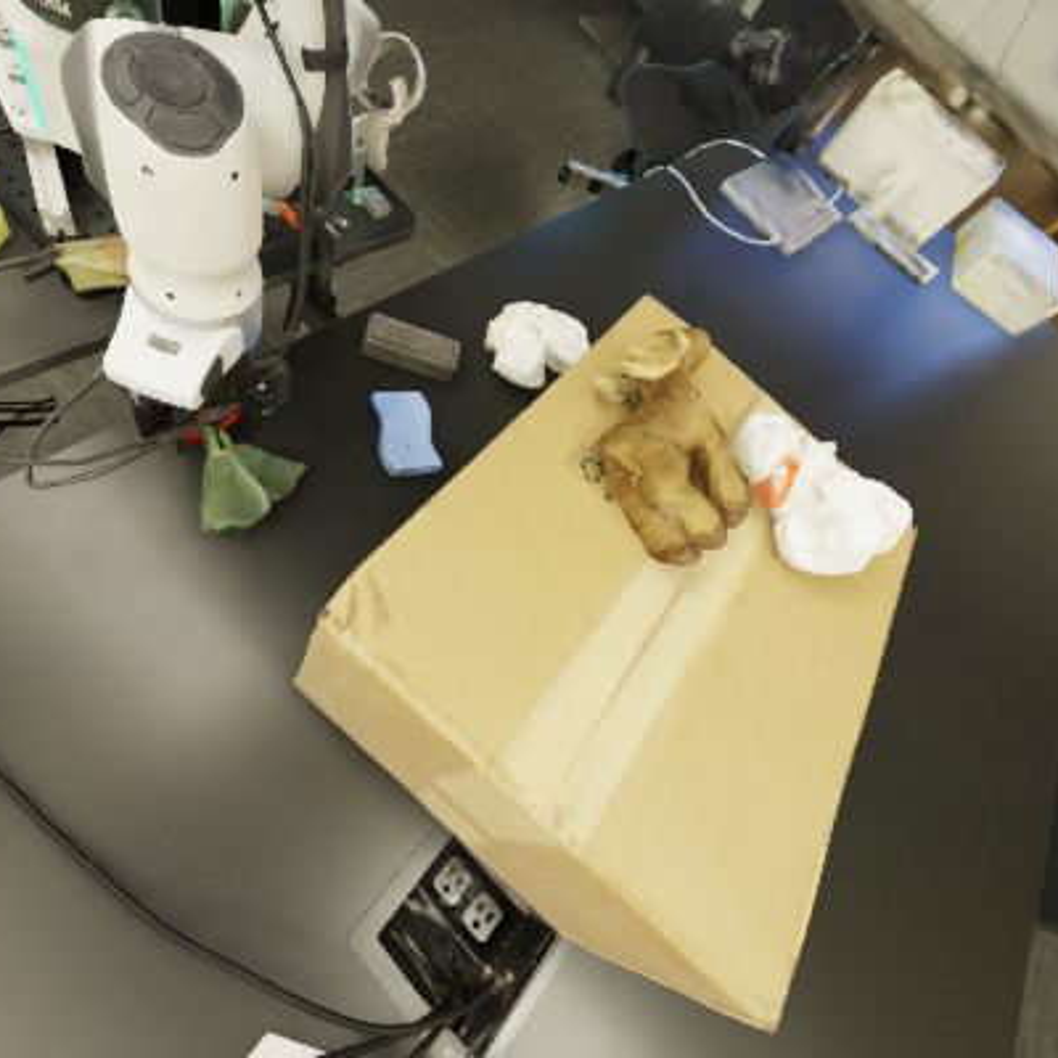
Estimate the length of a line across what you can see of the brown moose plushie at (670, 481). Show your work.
Actual size ≈ 18.3 cm
Edges: (636, 343), (691, 563)
Size in pixels = √((691 - 636)² + (563 - 343)²) = 227 px
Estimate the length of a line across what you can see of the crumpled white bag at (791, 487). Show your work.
Actual size ≈ 13.9 cm
Edges: (735, 441), (874, 555)
Size in pixels = √((874 - 735)² + (555 - 441)²) = 180 px
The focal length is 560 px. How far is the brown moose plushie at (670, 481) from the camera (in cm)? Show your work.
Depth = focal length × actual size / size in pixels = 560 × 18.3 / 227 = 45.1 cm
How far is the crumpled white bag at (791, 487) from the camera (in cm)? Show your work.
Depth = focal length × actual size / size in pixels = 560 × 13.9 / 180 = 43.2 cm
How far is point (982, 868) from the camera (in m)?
0.751
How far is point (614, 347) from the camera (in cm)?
51.5
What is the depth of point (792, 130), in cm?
140.5
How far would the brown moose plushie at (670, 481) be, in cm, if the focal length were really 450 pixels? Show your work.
Depth = focal length × actual size / size in pixels = 450 × 18.3 / 227 = 36.3 cm
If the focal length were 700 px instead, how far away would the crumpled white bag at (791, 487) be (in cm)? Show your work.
Depth = focal length × actual size / size in pixels = 700 × 13.9 / 180 = 54.1 cm
